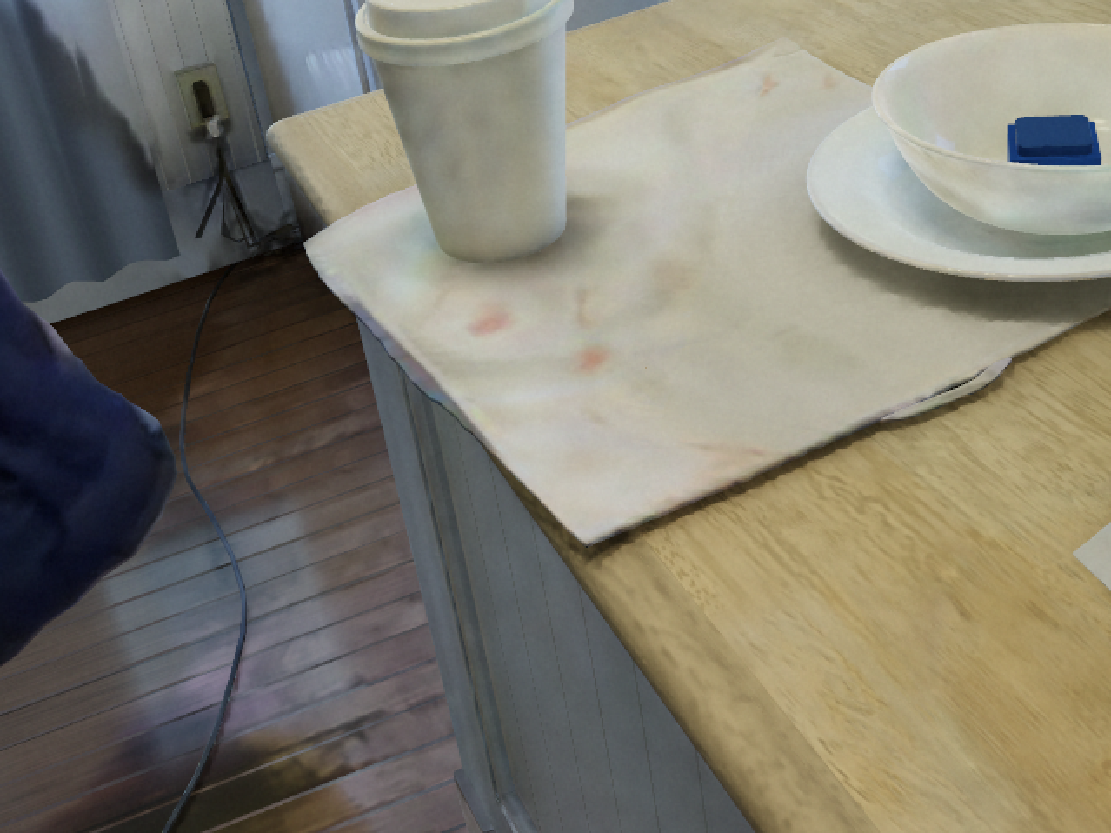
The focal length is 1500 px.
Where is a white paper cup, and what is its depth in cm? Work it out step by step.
Pixel: (466, 119)
Edges: (410, 165), (564, 137)
Size in the image = sqrt((564 - 410)^2 + (165 - 137)^2) = 157 px
True size ≈ 6.6 cm
Distance from the camera = focal length * true size / size in the image = 1500 * 6.6 / 157 = 63.1 cm
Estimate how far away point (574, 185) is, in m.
0.697
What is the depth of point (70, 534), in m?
0.712
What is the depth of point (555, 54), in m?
0.609
